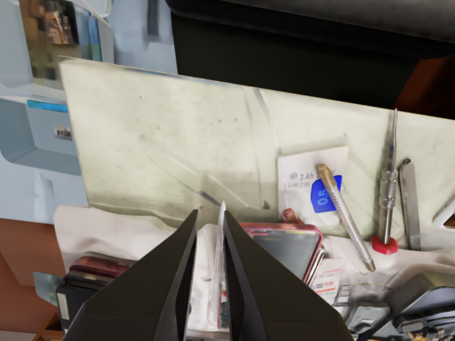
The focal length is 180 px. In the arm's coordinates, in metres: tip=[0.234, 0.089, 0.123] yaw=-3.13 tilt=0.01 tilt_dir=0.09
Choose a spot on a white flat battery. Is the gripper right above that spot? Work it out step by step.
White flat battery: pixel (294, 174)
Going straight down, the gripper lands at: (212, 185)
Error right in the image ≈ 0.063 m
Error up in the image ≈ 0.015 m
Image right, in the arm's axes = (cos(yaw), sin(yaw)) = (cos(-3.13), sin(-3.13)) = (-1.000, -0.012)
Image up, in the arm's axes = (-sin(yaw), cos(yaw)) = (0.012, -1.000)
Move = error right × image right + error up × image up = 0.063 × (-1.000, -0.012) + 0.015 × (0.012, -1.000) = (-0.063, -0.016) m
New position = tip + move = (0.234, 0.089) + (-0.063, -0.016) = (0.171, 0.073) m
Distance to move = √((-0.063)² + (-0.016)²) = 0.065 m
Lined up (within 0.02 m)? 0.065 ≥ 0.02, so no
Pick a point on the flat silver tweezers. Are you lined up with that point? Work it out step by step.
Flat silver tweezers: pixel (410, 196)
Going straight down, the gripper lands at: (212, 185)
Error right in the image ≈ 0.161 m
Error up in the image ≈ -0.001 m
Image right, in the arm's axes = (cos(yaw), sin(yaw)) = (cos(-3.13), sin(-3.13)) = (-1.000, -0.012)
Image up, in the arm's axes = (-sin(yaw), cos(yaw)) = (0.012, -1.000)
Move = error right × image right + error up × image up = 0.161 × (-1.000, -0.012) + (-0.001) × (0.012, -1.000) = (-0.161, -0.001) m
New position = tip + move = (0.234, 0.089) + (-0.161, -0.001) = (0.073, 0.088) m
Distance to move = √((-0.161)² + (-0.001)²) = 0.161 m
Lined up (within 0.02 m)? 0.161 ≥ 0.02, so no
